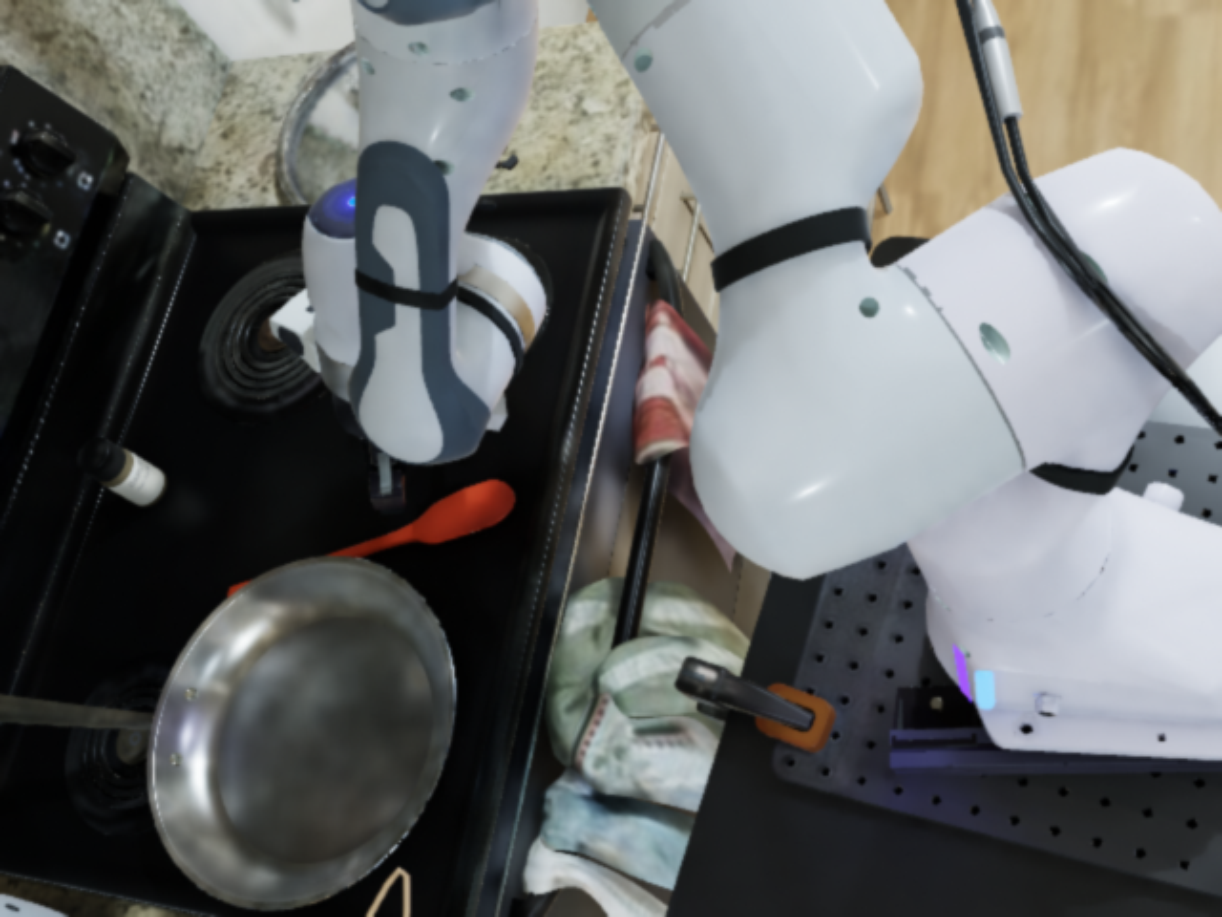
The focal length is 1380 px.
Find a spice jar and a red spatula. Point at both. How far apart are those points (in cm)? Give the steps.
Spice jar: pixel (123, 476), depth: about 140.2 cm
Red spatula: pixel (463, 509), depth: about 129.5 cm
Offset across the image: about 35.8 cm
Depth offset = 140.2 - 129.5 = 10.7 cm
Total distance = sqrt(offset across the image^2 + depth offset^2) = sqrt(35.8^2 + 10.7^2) = 37.4 cm
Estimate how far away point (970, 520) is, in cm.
69.0
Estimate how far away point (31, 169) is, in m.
1.405
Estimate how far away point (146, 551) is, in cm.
143.1
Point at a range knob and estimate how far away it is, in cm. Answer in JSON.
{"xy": [44, 151], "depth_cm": 140.1}
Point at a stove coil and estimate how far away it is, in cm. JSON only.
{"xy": [270, 341], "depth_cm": 147.4}
